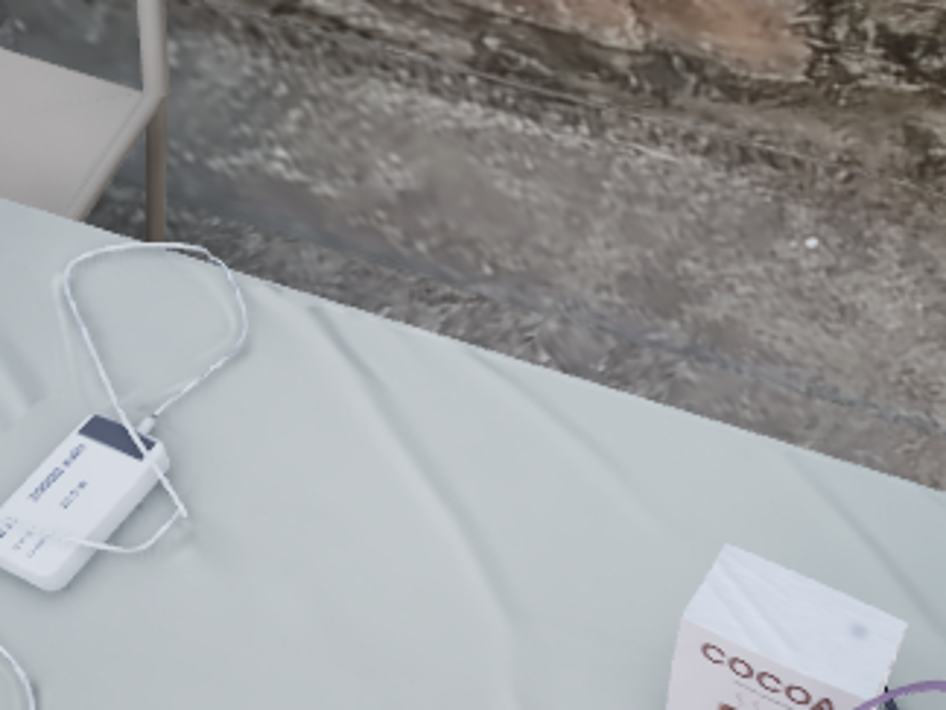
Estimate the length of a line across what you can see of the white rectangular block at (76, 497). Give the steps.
True span ≈ 10.2 cm
Endpoints: (45, 531), (133, 438)
Apparent span = √((133 - 45)² + (531 - 438)²) = 128 px
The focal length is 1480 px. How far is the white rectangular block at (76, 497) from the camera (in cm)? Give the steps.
Distance = focal length × true span / apparent span = 1480 × 10.2 / 128 = 117.9 cm
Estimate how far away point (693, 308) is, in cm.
191.8
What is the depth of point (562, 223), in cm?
197.7
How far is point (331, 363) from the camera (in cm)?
128.3
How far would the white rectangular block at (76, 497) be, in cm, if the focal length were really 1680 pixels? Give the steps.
Distance = focal length × true span / apparent span = 1680 × 10.2 / 128 = 133.9 cm
